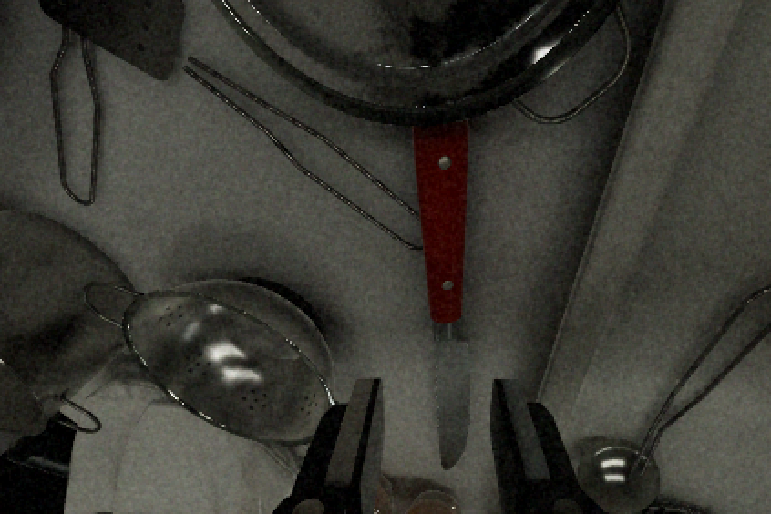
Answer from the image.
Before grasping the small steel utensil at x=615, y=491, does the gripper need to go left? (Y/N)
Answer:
N.
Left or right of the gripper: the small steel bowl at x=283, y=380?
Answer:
Left.
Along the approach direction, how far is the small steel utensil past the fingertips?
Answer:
6.3 cm.
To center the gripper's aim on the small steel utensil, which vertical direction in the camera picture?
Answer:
Down.
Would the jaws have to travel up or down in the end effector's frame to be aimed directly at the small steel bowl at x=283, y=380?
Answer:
Down.
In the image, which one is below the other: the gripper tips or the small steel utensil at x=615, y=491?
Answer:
The small steel utensil at x=615, y=491.
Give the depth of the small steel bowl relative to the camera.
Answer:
22.7 cm.
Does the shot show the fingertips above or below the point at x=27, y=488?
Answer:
Above.
